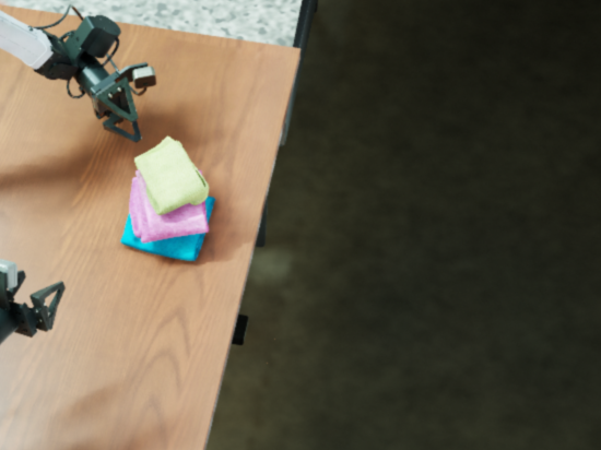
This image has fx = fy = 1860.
From this photo, how wide is the green folded cloth @ (169, 179)?
=> approximately 0.10 m
how far is the purple folded cloth @ (166, 226) from the green folded cloth @ (169, 179) in real life
=> approximately 0.09 m
